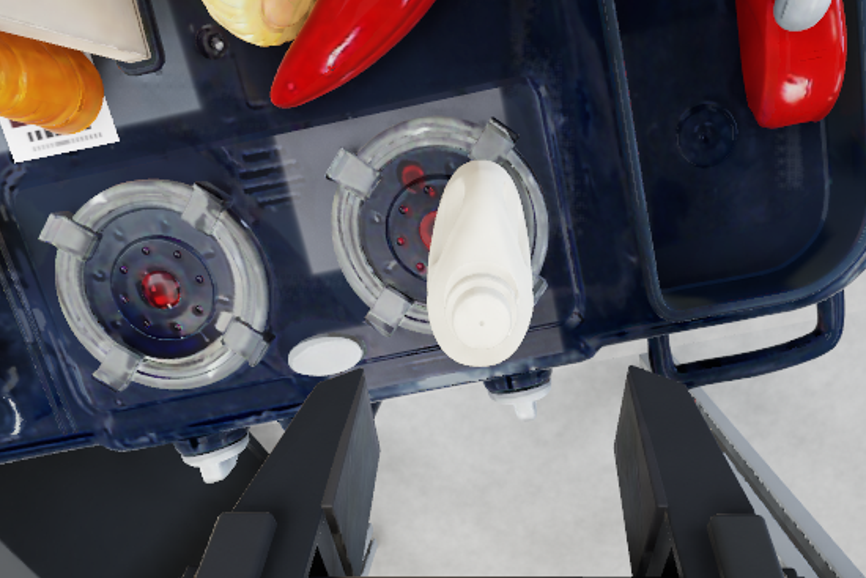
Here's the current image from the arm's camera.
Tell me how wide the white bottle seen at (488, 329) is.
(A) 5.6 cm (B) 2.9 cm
(B) 2.9 cm

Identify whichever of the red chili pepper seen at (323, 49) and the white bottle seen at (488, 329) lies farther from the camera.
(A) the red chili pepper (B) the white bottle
(A) the red chili pepper

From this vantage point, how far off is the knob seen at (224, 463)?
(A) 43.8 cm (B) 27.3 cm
(B) 27.3 cm

